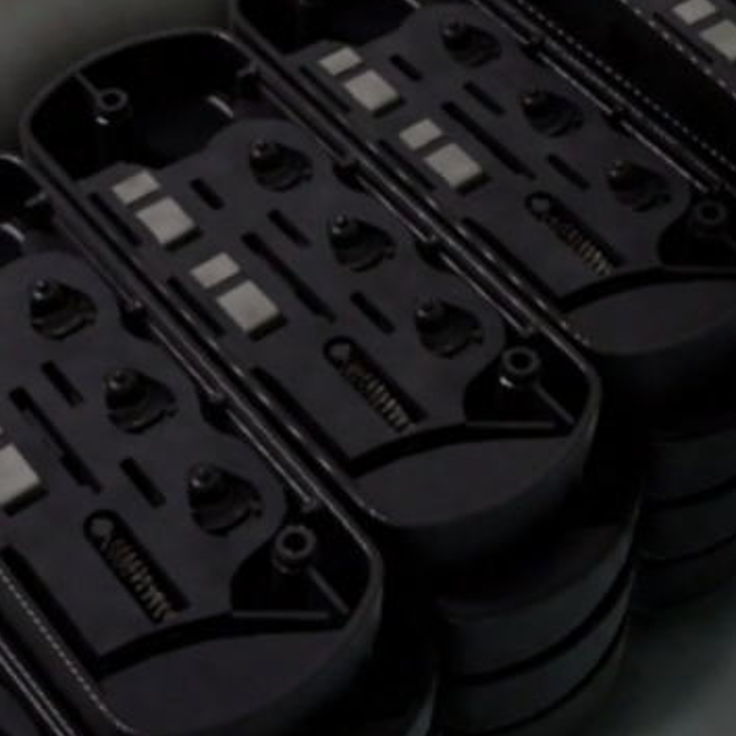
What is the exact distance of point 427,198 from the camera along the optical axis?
0.221 m

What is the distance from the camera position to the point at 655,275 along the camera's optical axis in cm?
21.7

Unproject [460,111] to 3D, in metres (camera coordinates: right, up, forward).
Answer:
(0.012, 0.033, 0.233)

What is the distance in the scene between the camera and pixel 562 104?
0.772 ft

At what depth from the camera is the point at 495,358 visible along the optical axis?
208 millimetres

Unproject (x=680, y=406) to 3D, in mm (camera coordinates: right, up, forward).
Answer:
(38, -5, 218)

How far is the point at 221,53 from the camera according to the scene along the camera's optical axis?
241mm

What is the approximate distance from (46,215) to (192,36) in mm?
34

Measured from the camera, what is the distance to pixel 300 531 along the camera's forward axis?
19.0cm

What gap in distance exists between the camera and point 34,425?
203mm

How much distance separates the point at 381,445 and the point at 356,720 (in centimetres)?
2.9

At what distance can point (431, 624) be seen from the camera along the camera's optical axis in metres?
0.202
